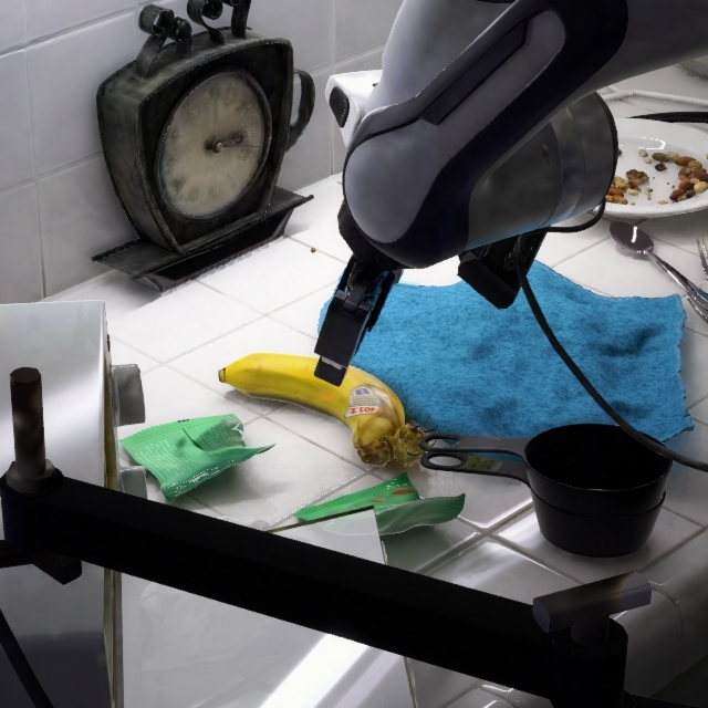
Work out whether the white rod seen at <644, 94> or the surface at <217, 252> is the more distant one.
Answer: The white rod seen at <644, 94>.
Please report the distance between the lens and the dark clock seen at <212, 166>. Use metres.
Answer: 1.80 m.
Depth to the green wrapper seen at <217, 449>, please. Use metres.
Answer: 1.55 m.
For the log: distance between the smaller measuring cup seen at <622, 540> and the green wrapper seen at <217, 449>? Use metres.
Answer: 0.30 m.
How far is the yellow banana seen at <283, 382> from the dark clock seen at <212, 166>? Use metres.
Answer: 0.26 m.
